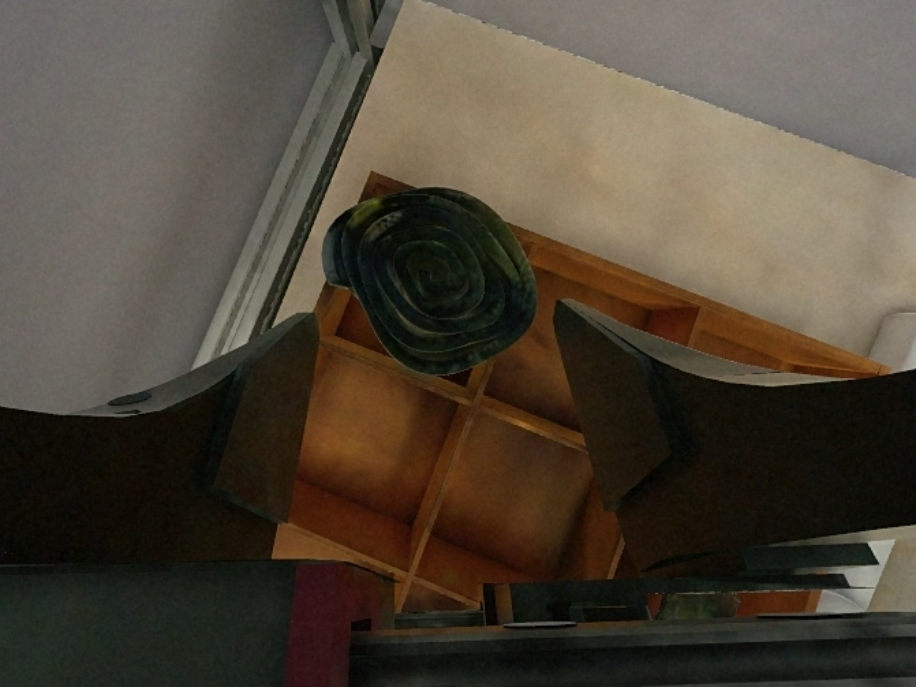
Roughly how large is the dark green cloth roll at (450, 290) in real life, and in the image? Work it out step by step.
True size ≈ 8.4 cm
Opposite edges: (370, 199), (502, 350)
Apparent size = √((502 − 370)² + (350 − 199)²) = 201 px
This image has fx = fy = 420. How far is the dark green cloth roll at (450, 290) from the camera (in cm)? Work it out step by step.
Distance from the camera = focal length × true size ÷ apparent size = 420 × 8.4 ÷ 201 = 17.6 cm
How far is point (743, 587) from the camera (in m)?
0.065
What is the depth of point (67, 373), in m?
0.194
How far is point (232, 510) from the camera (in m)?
0.093
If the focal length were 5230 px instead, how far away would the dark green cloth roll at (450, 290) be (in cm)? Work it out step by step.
Distance from the camera = focal length × true size ÷ apparent size = 5230 × 8.4 ÷ 201 = 218.6 cm
